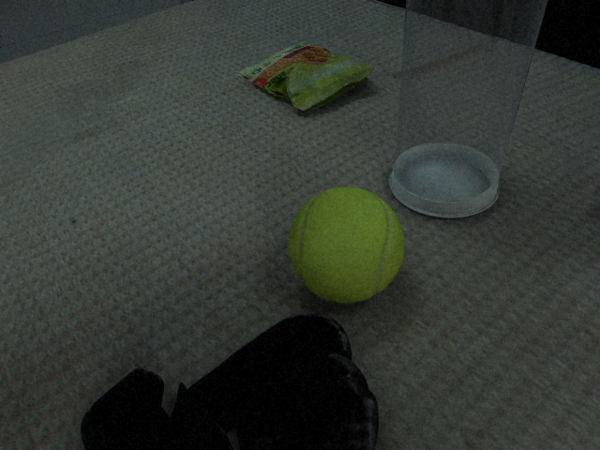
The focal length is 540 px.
How much farther off is the clear plastic cylinder at pixel (450, 109) than pixel (144, 380), in cm? Reply in plain English.
The difference in camera distance, the clear plastic cylinder at pixel (450, 109) minus pixel (144, 380), is 5.4 cm.
Say the depth of pixel (326, 428). Measure in cm. Reply in plain English.
The camera sees pixel (326, 428) at a depth of 21.7 cm.
Who is nearer to the camera, pixel (341, 94) or pixel (218, 427)? Reply in plain English.
The nearer to the camera, of pixel (341, 94) and pixel (218, 427), is pixel (218, 427).
How much greater is the camera distance to pixel (306, 318) than to pixel (117, 430), in cm? Reply in plain English.
Pixel (306, 318) is farther from the camera than pixel (117, 430) by 3.8 cm.
